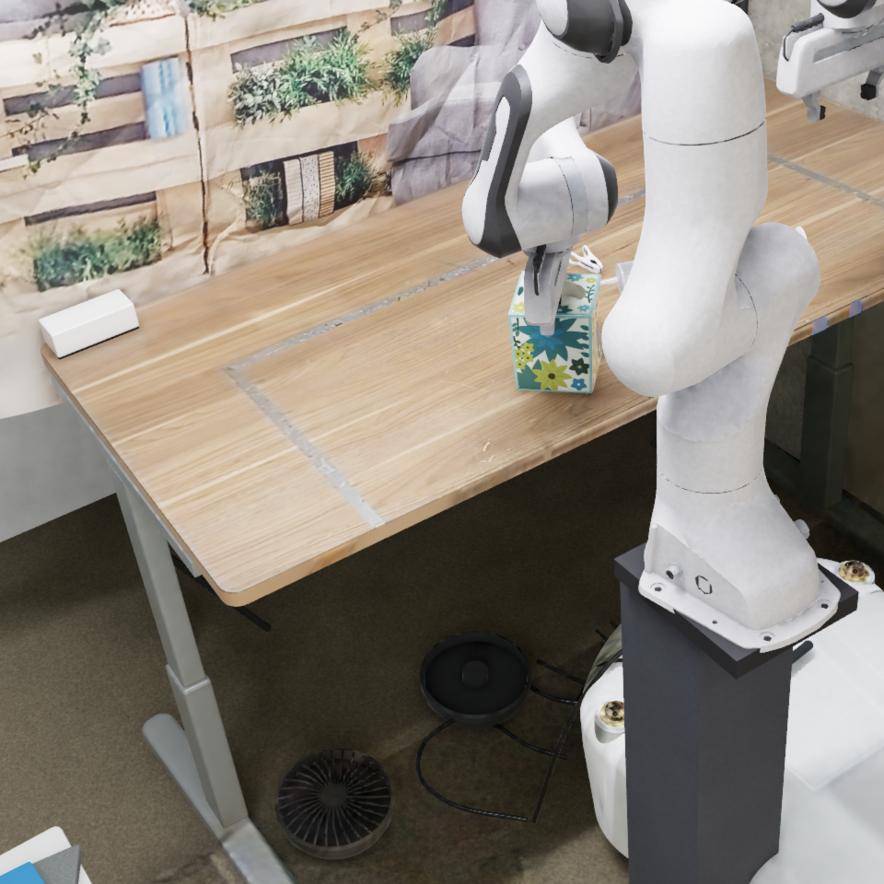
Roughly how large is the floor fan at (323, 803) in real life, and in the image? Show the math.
True size ~ 20.8 cm
Opposite edges: (274, 803), (394, 803)
Size in the image = 394 - 274 = 120 px
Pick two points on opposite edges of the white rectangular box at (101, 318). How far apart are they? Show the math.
True size ~ 14.9 cm
Opposite edges: (45, 341), (134, 306)
Size in the image = sqrt((134 - 45)**2 + (341 - 306)**2) = 96 px
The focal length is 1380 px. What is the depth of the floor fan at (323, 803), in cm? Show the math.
Distance = focal length * true size / size in the image = 1380 * 20.8 / 120 = 239.2 cm
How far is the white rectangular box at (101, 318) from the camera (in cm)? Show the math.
Distance = focal length * true size / size in the image = 1380 * 14.9 / 96 = 214.2 cm
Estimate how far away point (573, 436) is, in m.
1.820
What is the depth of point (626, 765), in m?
1.808
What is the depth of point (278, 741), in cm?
259.3
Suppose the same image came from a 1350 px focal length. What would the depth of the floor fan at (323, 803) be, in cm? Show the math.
Distance = focal length * true size / size in the image = 1350 * 20.8 / 120 = 234.0 cm
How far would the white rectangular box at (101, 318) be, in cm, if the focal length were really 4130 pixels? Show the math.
Distance = focal length * true size / size in the image = 4130 * 14.9 / 96 = 641.0 cm
